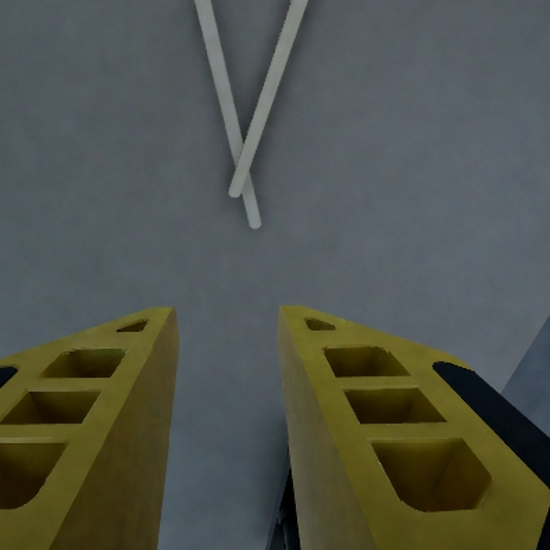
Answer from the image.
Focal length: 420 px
The scene depth at the wooden stick near x=263, y=103 is eighteen centimetres.
For the spot at x=443, y=184 versus the spot at x=27, y=68, the deeper object is the spot at x=443, y=184.
The z-distance from the camera to the spot at x=403, y=346 is seven centimetres.
From the look of it, the spot at x=231, y=261 is twenty-three centimetres from the camera.
